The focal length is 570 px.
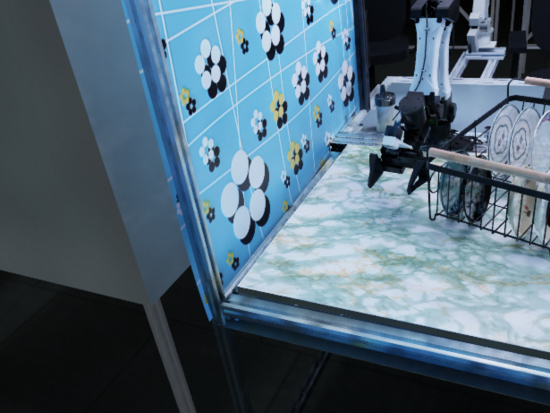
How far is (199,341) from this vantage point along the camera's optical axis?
216.7cm

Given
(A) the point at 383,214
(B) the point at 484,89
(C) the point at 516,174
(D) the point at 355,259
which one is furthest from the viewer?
(B) the point at 484,89

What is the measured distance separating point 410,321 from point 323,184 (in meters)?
0.568

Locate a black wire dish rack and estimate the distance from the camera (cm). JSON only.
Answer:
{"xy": [471, 160], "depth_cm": 111.0}

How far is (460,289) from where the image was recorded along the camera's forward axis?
1088mm

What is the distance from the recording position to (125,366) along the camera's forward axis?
6.913 ft

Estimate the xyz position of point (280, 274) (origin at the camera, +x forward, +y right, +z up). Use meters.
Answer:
(1.209, 0.012, -0.146)

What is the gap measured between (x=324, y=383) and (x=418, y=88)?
104.3cm

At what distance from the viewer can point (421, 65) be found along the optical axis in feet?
4.529

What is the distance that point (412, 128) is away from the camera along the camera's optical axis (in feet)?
4.398

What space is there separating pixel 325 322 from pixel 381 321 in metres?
0.110

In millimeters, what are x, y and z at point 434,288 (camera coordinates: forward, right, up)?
(1103, 312, -160)

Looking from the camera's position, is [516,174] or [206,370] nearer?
[516,174]

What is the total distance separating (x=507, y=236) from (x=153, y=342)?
4.854 feet

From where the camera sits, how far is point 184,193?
3.493 feet

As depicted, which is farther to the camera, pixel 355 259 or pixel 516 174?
pixel 355 259

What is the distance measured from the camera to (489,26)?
212.4cm

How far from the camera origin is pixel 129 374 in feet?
6.801
